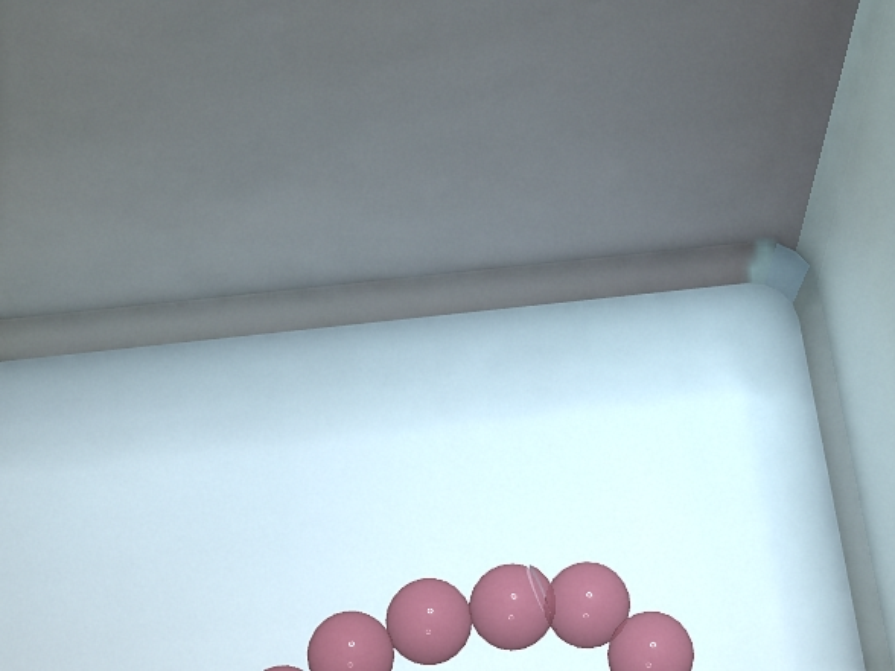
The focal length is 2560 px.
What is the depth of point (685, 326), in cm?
39.1
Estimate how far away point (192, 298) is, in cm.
38.3
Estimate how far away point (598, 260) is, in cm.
39.0
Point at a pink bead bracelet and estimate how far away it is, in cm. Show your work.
Pixel: (429, 604)
Opposite edges: (328, 616), (672, 616)
Size in pixels = 672 - 328 = 344 px
Real size ~ 4.8 cm
Depth = focal length * real size / size in pixels = 2560 * 4.8 / 344 = 35.7 cm
